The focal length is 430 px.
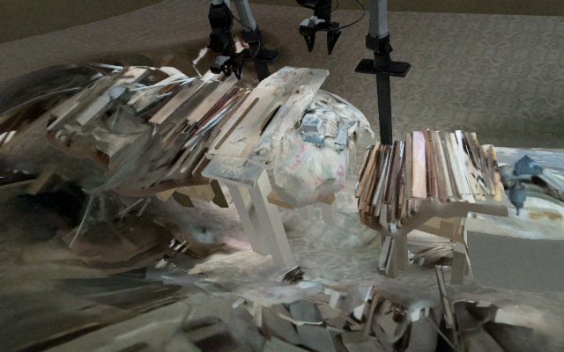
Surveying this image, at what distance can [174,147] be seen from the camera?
188.4cm

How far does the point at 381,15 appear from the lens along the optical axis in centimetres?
158.0

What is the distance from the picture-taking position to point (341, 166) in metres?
1.512

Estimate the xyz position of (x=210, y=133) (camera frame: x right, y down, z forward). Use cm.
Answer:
(-30.6, -18.2, 183.8)

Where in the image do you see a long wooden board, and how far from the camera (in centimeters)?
[268, 149], 150.5 centimeters

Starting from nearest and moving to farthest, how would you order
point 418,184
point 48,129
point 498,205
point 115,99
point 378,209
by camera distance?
1. point 498,205
2. point 418,184
3. point 378,209
4. point 48,129
5. point 115,99

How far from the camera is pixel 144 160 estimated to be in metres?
1.905

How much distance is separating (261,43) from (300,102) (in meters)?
0.508

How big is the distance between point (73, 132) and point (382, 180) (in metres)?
1.271

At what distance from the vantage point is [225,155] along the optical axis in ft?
5.098

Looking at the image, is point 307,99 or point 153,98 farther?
point 153,98

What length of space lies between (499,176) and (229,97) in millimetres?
1168

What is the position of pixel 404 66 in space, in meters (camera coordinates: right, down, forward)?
(0.484, -0.435, 1.713)

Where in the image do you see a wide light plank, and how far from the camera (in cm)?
[235, 144], 158.5 cm

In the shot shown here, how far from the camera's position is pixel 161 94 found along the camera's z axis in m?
2.016

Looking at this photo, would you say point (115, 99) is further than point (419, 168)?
Yes

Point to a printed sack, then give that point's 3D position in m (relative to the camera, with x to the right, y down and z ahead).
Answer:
[306,175], at (0.082, -0.002, 1.468)

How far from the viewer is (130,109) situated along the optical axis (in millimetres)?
1921

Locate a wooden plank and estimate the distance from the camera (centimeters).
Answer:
(221,87), 174.2 centimeters

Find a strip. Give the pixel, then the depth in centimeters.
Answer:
(367, 172), 163.9 centimeters

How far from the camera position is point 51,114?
1.837 meters

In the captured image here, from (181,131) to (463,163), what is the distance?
1.156 meters
